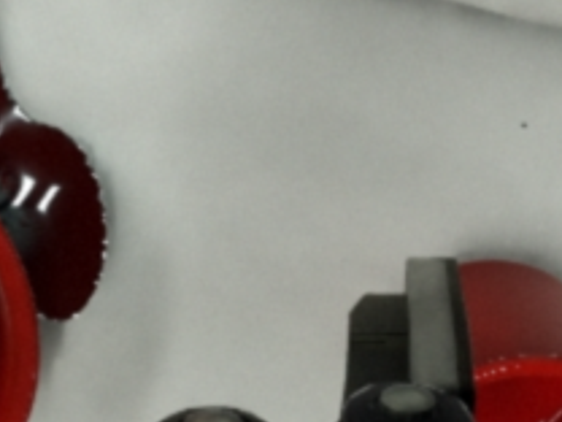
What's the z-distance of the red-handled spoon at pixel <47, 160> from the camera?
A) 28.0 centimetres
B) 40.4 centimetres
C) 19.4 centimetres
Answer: B
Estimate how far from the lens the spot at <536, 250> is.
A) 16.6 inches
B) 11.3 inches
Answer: A
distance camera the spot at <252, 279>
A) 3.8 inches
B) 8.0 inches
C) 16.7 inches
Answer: C
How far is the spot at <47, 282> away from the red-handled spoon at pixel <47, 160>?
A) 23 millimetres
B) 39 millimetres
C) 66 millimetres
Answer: B
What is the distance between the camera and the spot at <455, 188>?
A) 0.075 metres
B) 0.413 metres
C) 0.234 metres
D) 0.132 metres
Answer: B
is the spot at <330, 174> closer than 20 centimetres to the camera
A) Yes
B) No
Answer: B
